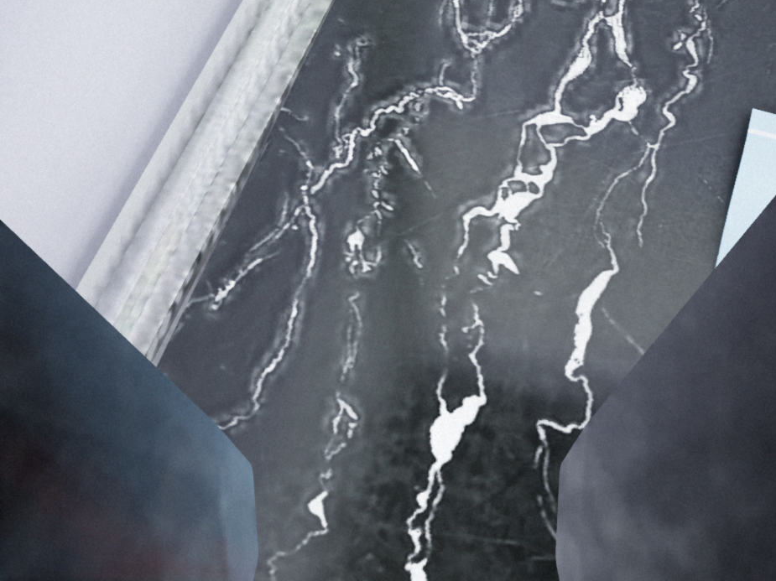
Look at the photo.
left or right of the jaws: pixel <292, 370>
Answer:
left
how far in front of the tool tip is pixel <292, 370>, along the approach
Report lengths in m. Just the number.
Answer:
0.230
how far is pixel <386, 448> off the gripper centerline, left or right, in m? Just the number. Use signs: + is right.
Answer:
-0.013
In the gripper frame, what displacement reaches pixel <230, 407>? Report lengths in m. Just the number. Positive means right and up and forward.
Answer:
-0.068, -0.103, 0.219
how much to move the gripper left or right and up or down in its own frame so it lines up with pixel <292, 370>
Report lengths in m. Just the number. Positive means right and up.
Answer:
-0.047, -0.094
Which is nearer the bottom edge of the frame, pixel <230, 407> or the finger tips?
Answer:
the finger tips
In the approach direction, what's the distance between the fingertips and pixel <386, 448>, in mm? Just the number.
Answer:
208
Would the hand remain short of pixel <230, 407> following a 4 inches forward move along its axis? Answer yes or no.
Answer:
yes
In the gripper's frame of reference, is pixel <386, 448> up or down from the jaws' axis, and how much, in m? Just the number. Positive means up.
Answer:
-0.113
